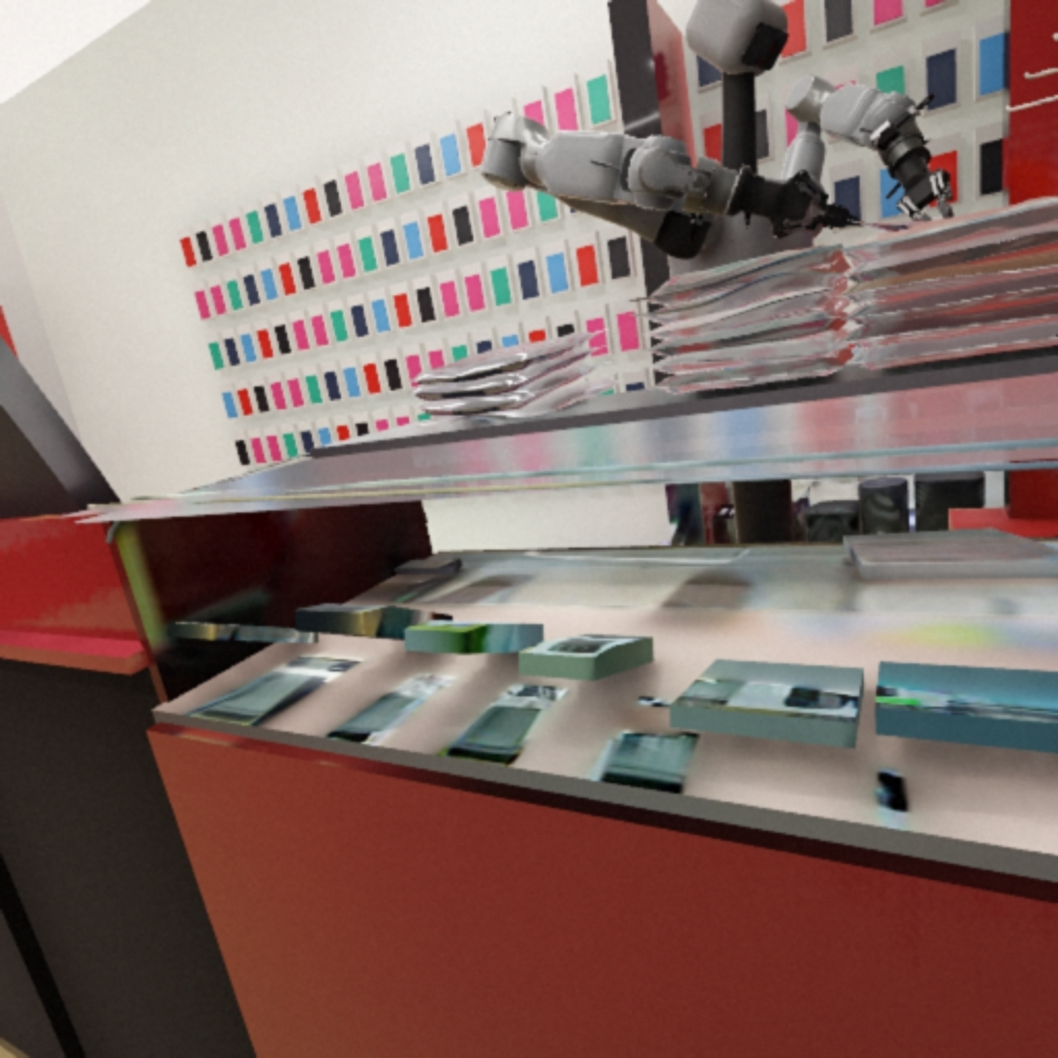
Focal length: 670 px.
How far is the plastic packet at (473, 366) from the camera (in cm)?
87.7
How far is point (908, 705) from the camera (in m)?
0.370
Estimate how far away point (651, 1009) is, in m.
0.446
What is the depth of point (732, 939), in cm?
39.9
